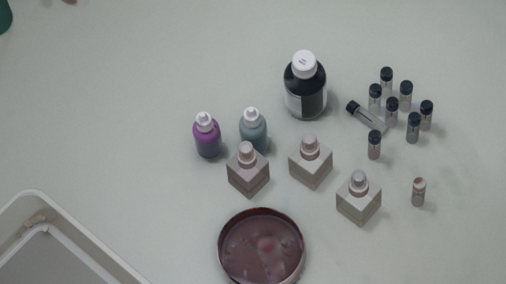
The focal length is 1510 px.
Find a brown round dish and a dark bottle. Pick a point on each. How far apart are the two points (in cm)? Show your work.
Brown round dish: at (267, 246), depth ≈ 168.3 cm
Dark bottle: at (307, 95), depth ≈ 169.1 cm
Difference in the image plane ≈ 17.4 cm
Depth difference = 169.1 - 168.3 = 0.8 cm
Distance = √(difference in the image plane² + depth difference²) = √(17.4² + 0.8²) = 17.4 cm
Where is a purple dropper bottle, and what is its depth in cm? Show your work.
Pixel: (208, 149)
Edges: (194, 141), (221, 136)
Span in the image = √((221 - 194)² + (141 - 136)²) = 27 px
Actual span ≈ 3.1 cm
Depth = focal length · actual span / span in the image = 1510 · 3.1 / 27 = 173.4 cm
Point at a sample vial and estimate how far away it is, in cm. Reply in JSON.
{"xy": [404, 102], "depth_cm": 172.0}
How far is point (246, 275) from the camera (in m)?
1.669
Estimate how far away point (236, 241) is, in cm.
168.7
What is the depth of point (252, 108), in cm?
165.5
